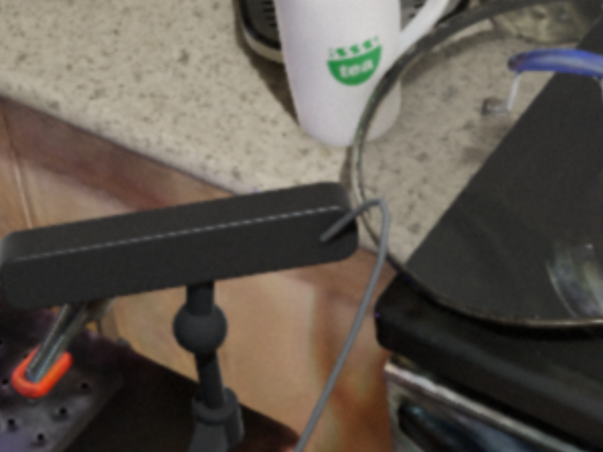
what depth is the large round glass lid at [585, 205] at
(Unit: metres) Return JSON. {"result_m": 1.9}
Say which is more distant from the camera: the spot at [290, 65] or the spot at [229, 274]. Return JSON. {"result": "spot at [290, 65]"}
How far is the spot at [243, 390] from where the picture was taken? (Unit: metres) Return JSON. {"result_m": 2.3}
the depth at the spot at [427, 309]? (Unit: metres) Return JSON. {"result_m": 1.9}
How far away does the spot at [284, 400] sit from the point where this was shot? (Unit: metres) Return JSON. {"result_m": 2.3}
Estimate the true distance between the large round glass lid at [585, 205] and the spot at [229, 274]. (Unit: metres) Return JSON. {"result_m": 0.5}
